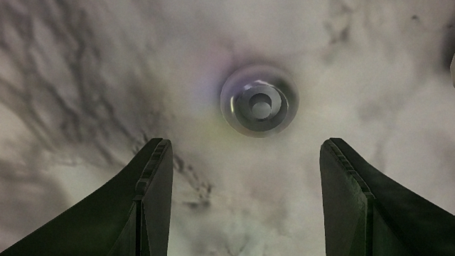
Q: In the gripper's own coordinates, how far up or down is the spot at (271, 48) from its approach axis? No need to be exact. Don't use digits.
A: Five centimetres up
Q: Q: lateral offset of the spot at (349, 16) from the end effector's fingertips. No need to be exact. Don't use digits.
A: Four centimetres right
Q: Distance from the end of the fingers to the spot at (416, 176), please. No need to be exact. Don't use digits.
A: Ten centimetres
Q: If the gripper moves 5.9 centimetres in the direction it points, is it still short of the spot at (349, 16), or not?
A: Nope
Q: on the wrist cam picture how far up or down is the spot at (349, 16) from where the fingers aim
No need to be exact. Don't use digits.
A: Six centimetres up
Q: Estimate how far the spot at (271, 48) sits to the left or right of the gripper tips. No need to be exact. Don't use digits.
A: One centimetre right
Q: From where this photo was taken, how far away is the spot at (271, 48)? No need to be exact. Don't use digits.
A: Sixteen centimetres
